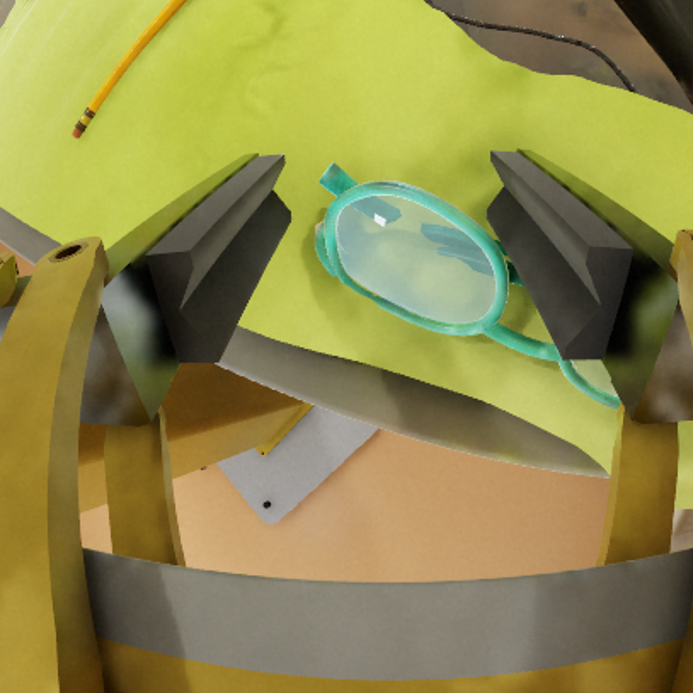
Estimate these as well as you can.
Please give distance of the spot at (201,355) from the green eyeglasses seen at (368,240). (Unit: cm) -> approx. 6 cm
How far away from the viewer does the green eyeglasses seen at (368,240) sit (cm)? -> approx. 11 cm
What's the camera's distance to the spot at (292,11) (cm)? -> approx. 15 cm
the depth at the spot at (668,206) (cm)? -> approx. 10 cm
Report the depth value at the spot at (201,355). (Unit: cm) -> approx. 7 cm
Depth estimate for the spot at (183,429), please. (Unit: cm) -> approx. 57 cm
